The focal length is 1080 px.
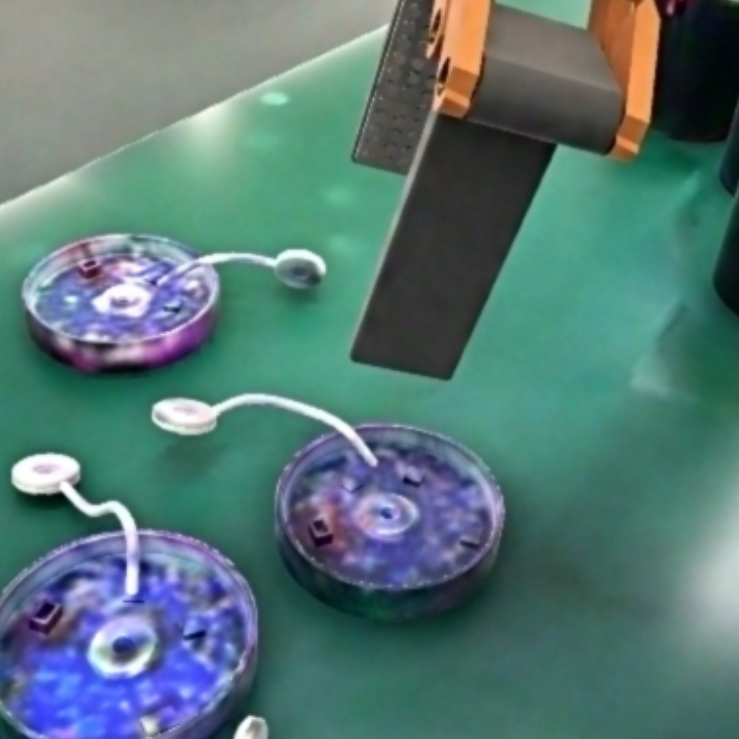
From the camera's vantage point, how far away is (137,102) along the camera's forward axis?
504 millimetres

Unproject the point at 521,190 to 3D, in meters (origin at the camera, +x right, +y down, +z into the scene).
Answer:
(0.027, -0.032, 0.189)

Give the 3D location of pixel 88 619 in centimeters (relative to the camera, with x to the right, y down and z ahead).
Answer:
(-6.6, 5.9, 26.7)

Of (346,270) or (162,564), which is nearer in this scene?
(162,564)

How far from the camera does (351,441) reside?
1.013 feet

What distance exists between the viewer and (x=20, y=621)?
0.27 metres

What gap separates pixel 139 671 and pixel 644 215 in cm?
28.3

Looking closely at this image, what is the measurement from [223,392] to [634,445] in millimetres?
129

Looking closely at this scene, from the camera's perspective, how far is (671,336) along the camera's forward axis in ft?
1.24

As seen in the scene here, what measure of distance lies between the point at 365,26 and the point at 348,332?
289 mm

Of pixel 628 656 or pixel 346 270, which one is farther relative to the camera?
pixel 346 270

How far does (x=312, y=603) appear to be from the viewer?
0.28 metres

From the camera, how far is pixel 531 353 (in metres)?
0.37

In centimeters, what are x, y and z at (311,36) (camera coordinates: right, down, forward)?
(-3.1, -18.0, 57.9)

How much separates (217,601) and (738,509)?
15.3 centimetres

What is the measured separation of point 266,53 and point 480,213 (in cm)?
39.5

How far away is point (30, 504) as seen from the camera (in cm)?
30.2

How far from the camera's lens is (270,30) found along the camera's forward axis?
0.58 metres

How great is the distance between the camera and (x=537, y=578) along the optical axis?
0.956 feet

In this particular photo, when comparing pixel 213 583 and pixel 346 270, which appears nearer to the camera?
pixel 213 583

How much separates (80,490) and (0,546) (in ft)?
0.08
